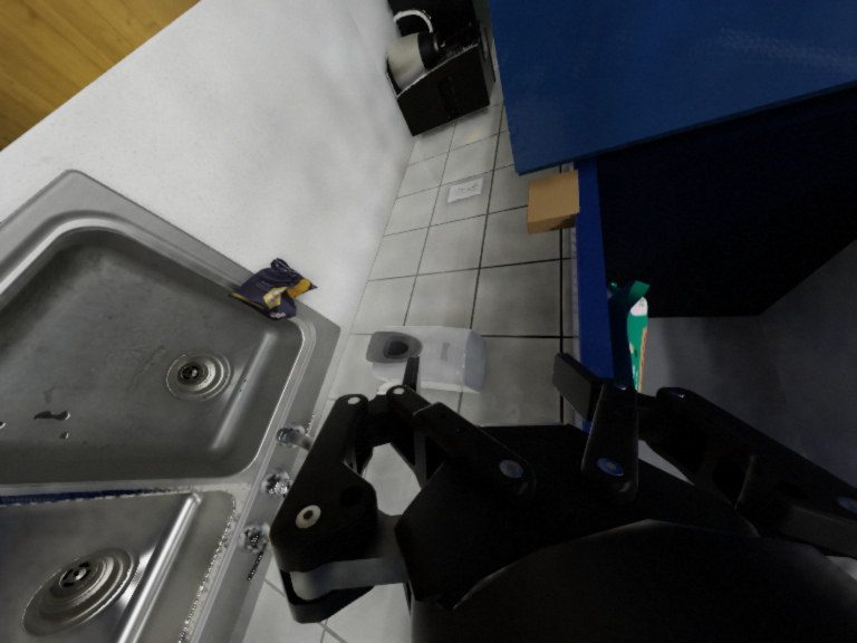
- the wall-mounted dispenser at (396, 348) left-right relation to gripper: left
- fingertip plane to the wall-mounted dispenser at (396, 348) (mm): 380
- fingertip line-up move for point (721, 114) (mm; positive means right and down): [+189, -170]
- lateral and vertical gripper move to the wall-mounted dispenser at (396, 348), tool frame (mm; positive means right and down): [-110, +144]
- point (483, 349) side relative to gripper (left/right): right
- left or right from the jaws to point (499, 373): right
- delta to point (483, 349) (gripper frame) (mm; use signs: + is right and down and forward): [+86, +151, +392]
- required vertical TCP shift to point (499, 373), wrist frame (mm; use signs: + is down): +191
